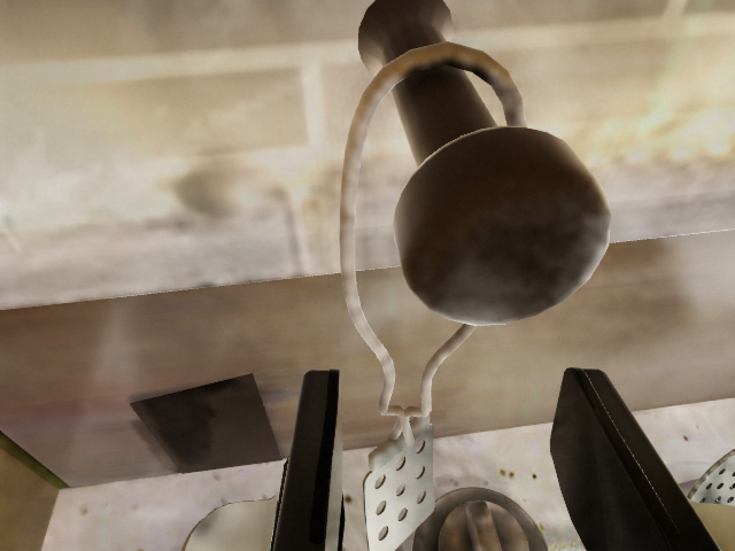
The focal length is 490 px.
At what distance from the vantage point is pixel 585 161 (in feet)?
0.303

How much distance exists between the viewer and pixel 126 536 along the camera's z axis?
0.204 metres

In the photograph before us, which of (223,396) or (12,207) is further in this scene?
(223,396)

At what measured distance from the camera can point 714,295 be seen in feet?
0.572

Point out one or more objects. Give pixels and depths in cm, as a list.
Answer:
- hanging metal utensil [369,102]: 5.5 cm

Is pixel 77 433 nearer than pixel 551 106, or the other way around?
pixel 551 106

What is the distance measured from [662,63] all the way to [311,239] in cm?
6.8

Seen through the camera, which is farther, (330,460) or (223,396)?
(223,396)

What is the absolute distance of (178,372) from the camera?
0.166m

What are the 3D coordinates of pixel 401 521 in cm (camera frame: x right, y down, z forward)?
(1.0, 7.1, 14.1)

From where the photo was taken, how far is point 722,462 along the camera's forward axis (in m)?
0.130

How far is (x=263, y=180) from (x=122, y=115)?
0.024 m

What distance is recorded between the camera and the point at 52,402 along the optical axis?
0.169 meters

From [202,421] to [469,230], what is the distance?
7.17 inches

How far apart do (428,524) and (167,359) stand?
0.409 feet

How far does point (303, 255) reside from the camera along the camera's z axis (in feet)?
0.330

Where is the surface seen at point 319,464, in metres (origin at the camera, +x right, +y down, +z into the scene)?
(-0.007, 0.027, 0.069)

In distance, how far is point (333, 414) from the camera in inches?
3.07
